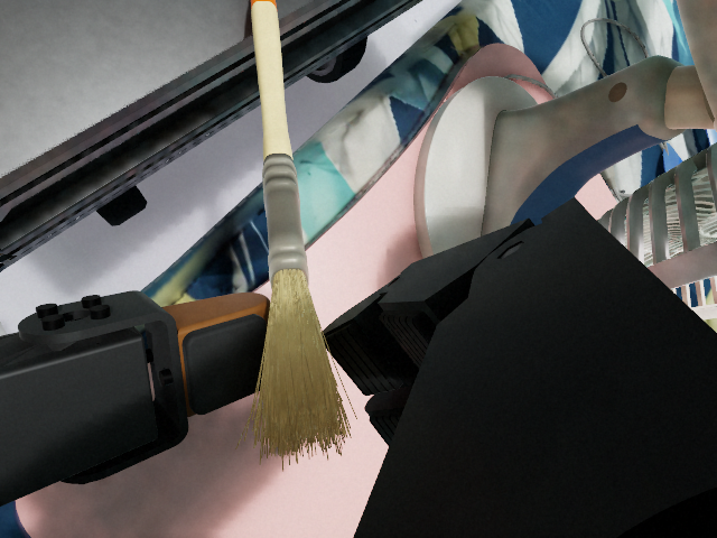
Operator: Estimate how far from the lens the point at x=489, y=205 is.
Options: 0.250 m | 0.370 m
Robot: 0.370 m
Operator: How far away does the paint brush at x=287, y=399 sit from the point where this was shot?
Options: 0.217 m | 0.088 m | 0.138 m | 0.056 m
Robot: 0.088 m
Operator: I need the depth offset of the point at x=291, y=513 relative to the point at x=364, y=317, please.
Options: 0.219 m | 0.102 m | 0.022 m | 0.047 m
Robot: 0.219 m
